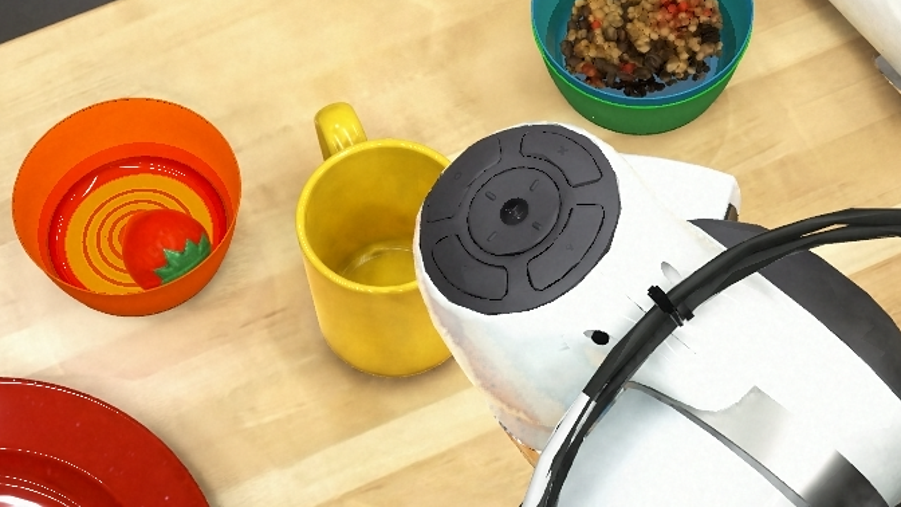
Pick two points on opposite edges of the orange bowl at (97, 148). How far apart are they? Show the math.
Real size ≈ 11.7 cm
Edge pixels: (53, 281), (211, 123)
Size in the image = √((211 − 53)² + (281 − 123)²) = 223 px
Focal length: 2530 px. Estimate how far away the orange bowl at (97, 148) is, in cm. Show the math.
Depth = focal length × real size ÷ size in the image = 2530 × 11.7 ÷ 223 = 132.7 cm
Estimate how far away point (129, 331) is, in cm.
131.5
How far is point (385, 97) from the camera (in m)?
1.388
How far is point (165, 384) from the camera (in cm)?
129.8
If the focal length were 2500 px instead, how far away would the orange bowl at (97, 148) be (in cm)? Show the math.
Depth = focal length × real size ÷ size in the image = 2500 × 11.7 ÷ 223 = 131.2 cm
